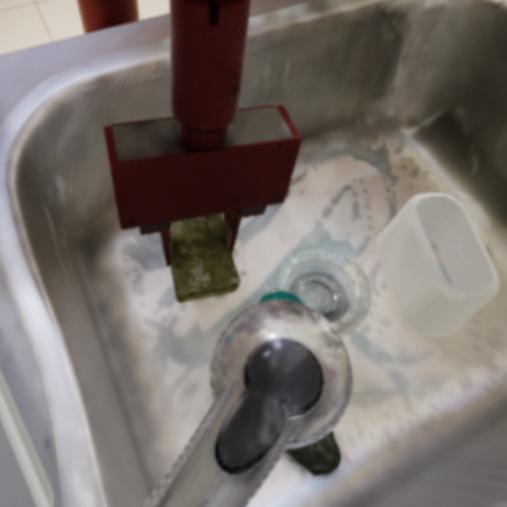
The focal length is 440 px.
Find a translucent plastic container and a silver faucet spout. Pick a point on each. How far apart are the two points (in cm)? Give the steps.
Translucent plastic container: at (426, 279), depth ≈ 46.7 cm
Silver faucet spout: at (289, 399), depth ≈ 15.1 cm
Gap across the image ≈ 19.9 cm
Depth gap = 46.7 - 15.1 = 31.6 cm
Straight-line distance = √(gap across the image² + depth gap²) = √(19.9² + 31.6²) = 37.3 cm
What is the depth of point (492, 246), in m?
0.59
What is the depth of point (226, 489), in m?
0.15
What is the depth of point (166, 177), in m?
0.33
